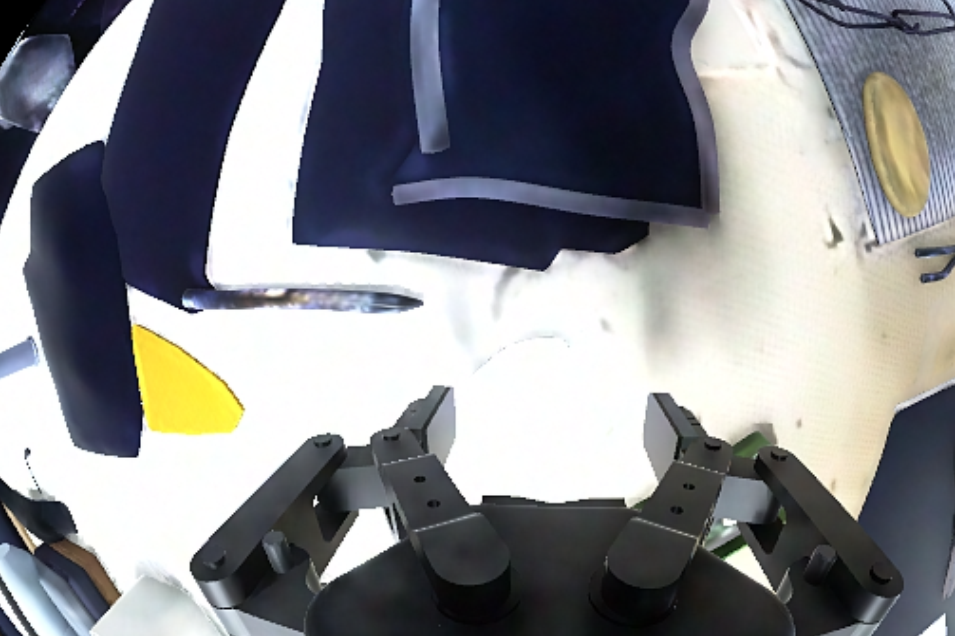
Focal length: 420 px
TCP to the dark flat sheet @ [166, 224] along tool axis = 2.9 centimetres
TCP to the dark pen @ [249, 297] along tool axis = 2.3 centimetres
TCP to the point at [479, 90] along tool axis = 1.9 centimetres
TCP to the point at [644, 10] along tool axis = 1.9 centimetres
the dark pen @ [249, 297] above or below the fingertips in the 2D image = above
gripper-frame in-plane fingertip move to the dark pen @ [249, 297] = 13.9 centimetres left; 4.3 centimetres up
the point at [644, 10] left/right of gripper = right
